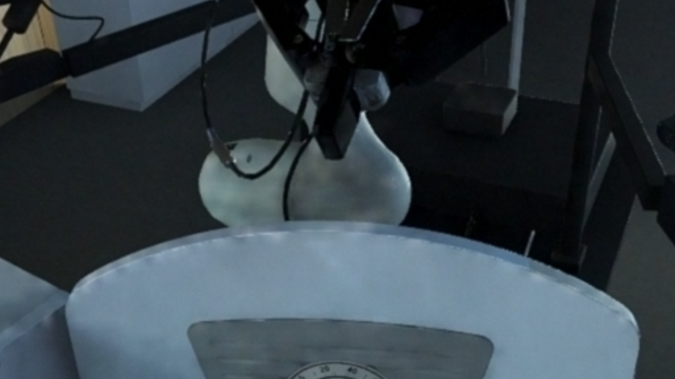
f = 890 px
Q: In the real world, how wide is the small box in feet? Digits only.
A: 0.5
